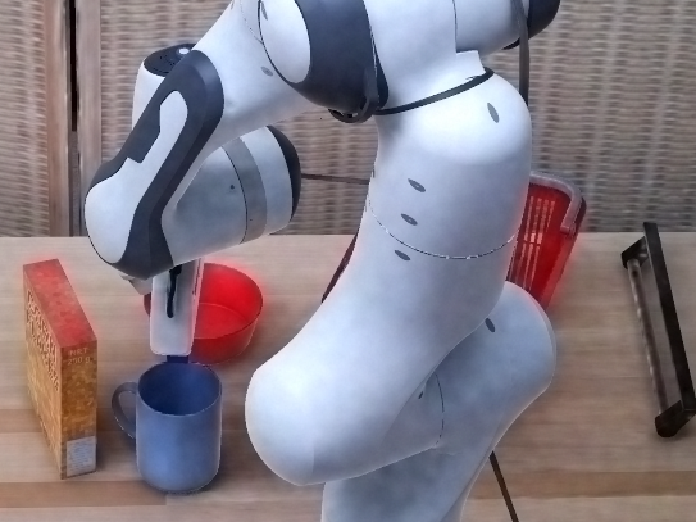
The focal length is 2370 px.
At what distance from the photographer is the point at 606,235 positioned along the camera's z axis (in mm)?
2542

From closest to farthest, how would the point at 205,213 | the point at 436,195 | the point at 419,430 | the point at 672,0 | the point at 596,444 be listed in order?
1. the point at 436,195
2. the point at 419,430
3. the point at 205,213
4. the point at 596,444
5. the point at 672,0

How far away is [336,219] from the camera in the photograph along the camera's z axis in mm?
2631

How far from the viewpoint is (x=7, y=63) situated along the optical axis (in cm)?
247.7

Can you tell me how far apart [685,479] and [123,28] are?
0.733m

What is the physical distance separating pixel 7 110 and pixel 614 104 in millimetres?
651

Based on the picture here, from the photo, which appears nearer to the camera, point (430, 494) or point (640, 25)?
point (430, 494)

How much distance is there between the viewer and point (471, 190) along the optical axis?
1.590m

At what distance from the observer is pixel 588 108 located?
2557 millimetres

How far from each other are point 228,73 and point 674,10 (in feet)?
2.790

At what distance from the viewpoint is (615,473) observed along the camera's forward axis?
2253mm

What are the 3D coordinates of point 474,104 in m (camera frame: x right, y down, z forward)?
(0.085, -0.104, 1.580)

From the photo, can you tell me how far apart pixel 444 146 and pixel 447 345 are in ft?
0.598

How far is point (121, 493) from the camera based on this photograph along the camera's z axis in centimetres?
219.8

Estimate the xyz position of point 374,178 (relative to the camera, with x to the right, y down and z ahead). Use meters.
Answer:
(0.019, -0.057, 1.640)

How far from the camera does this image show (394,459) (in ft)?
5.814

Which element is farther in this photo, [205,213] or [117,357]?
[117,357]
